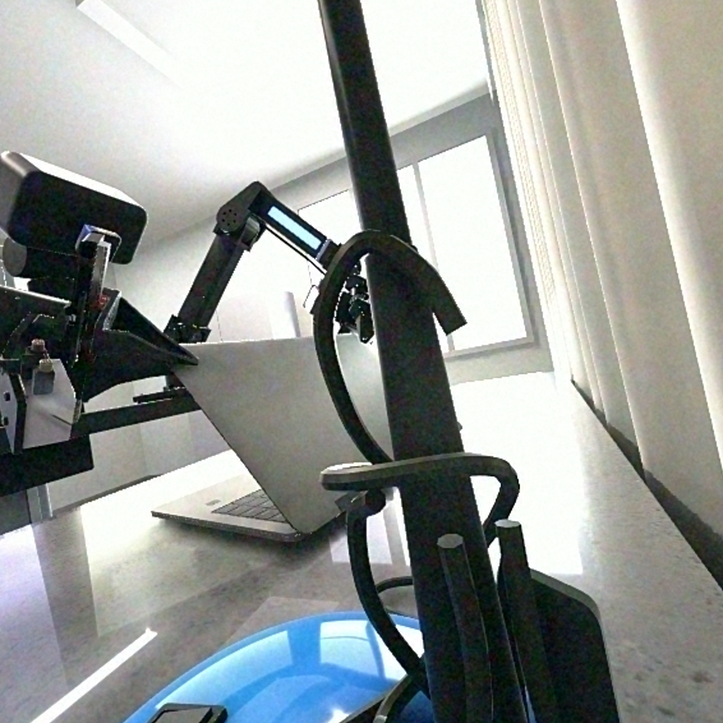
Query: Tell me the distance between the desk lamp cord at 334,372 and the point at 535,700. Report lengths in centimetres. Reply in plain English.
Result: That's roughly 6.1cm.
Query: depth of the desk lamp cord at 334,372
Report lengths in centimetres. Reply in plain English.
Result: Somewhere near 7.3cm.
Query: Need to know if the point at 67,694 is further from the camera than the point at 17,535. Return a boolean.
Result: False
